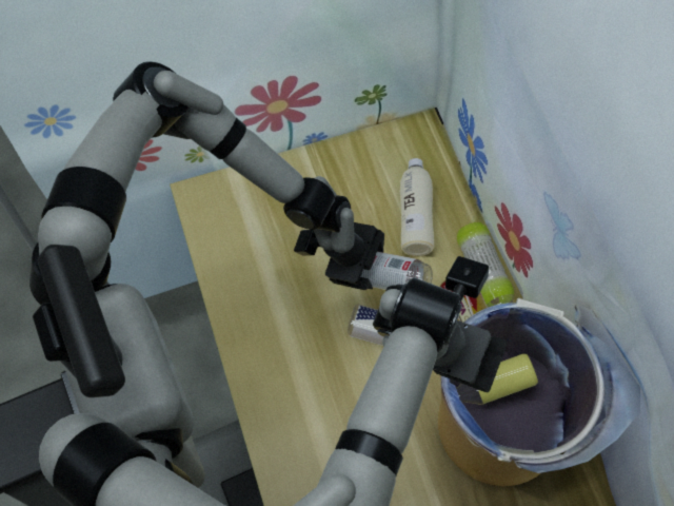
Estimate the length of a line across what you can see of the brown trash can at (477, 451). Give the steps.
True span: about 17.9 cm
Edge pixels: (438, 419), (518, 484)
Apparent span = sqrt((518 - 438)^2 + (484 - 419)^2) = 103 px
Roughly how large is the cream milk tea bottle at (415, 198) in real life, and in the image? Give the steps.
True span: about 18.9 cm
Edge pixels: (415, 165), (417, 256)
Apparent span = sqrt((417 - 415)^2 + (256 - 165)^2) = 91 px
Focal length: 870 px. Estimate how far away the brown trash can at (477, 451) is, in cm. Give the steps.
Depth = focal length * true span / apparent span = 870 * 17.9 / 103 = 151.2 cm
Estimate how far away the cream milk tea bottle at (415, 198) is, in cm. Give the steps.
Depth = focal length * true span / apparent span = 870 * 18.9 / 91 = 180.7 cm
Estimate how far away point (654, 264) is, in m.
1.089
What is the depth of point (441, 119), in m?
1.894
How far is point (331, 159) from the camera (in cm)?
186.0
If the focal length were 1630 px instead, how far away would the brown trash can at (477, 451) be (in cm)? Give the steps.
Depth = focal length * true span / apparent span = 1630 * 17.9 / 103 = 283.3 cm
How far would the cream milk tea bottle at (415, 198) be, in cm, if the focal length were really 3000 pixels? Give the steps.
Depth = focal length * true span / apparent span = 3000 * 18.9 / 91 = 623.1 cm
